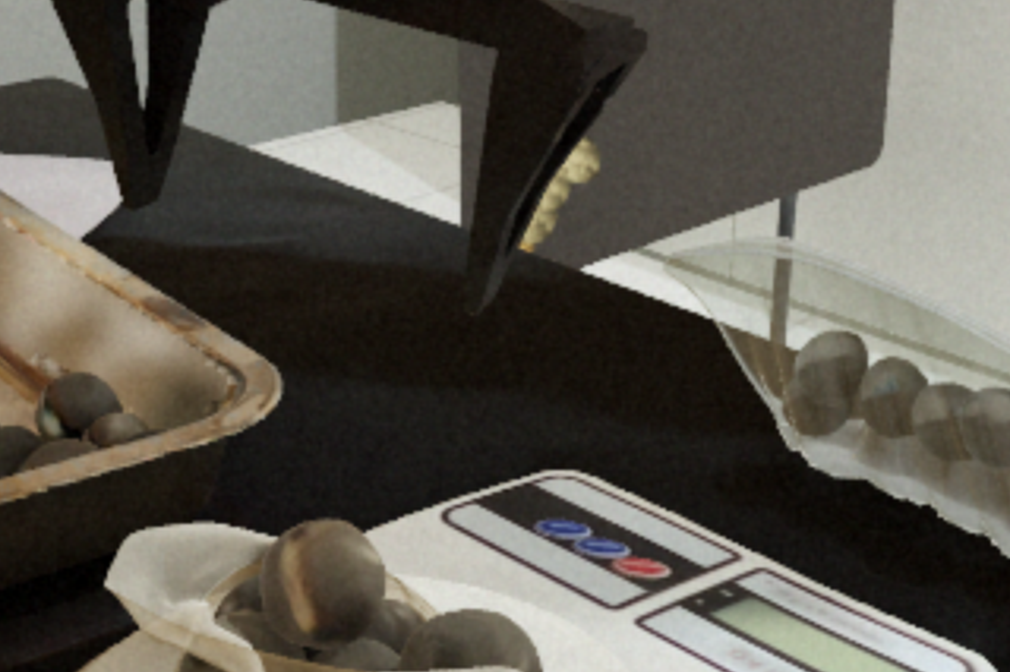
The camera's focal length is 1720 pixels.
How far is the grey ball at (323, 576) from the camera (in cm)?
36.8
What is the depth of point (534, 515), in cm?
51.4
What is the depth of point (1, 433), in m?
0.53
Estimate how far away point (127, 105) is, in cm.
43.6
